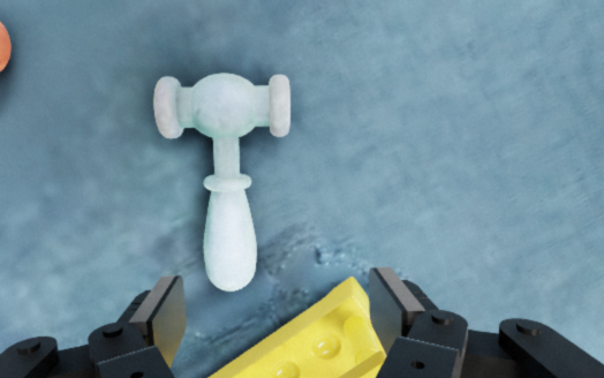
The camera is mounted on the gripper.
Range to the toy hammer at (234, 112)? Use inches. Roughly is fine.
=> 8 in
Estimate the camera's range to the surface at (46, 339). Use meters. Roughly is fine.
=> 0.10 m
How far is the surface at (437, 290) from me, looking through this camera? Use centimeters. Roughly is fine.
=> 27 cm
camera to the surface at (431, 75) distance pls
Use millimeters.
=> 251 mm
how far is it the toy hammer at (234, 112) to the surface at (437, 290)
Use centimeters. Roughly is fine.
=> 17 cm
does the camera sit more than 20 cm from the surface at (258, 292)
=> yes
